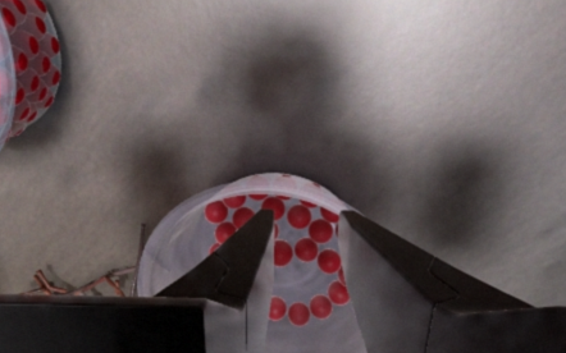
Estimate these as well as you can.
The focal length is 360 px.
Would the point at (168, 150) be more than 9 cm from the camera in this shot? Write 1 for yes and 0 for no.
1

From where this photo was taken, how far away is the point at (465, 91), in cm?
around 16.7 cm

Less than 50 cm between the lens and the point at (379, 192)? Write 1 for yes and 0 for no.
1

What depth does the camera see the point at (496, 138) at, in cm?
around 17.5 cm

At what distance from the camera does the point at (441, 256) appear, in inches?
around 7.9 in

